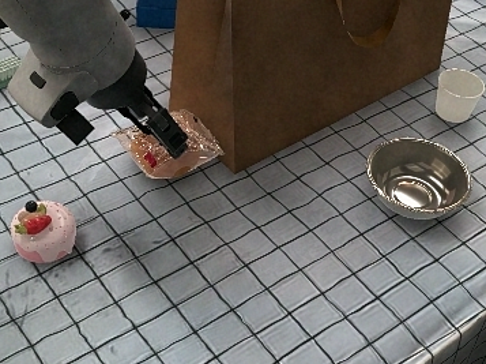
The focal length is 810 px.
The span of the white cup from edge to edge is 0.056 m.
Comparing the pink cake toy located at (51, 232) and the silver metal bowl, the smaller distance from the camera belongs to the pink cake toy.
Measured across, the silver metal bowl comes to 0.130 m.
